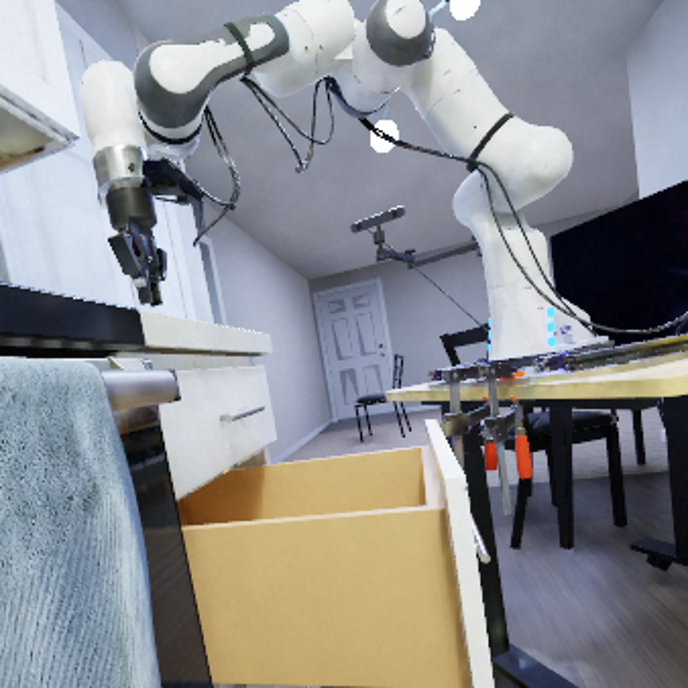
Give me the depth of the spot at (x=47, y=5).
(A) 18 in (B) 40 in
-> B
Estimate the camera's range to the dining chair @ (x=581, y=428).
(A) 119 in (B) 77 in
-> B
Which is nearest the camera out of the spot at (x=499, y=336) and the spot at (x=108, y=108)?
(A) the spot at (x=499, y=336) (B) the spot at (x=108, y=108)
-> B
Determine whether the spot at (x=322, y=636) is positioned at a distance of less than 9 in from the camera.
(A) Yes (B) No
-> B
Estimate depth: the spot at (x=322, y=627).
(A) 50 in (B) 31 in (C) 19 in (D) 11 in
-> C
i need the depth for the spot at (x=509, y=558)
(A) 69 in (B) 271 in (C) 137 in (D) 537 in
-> A
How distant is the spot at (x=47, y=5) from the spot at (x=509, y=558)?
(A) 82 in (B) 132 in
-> A
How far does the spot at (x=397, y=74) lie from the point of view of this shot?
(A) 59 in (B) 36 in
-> B
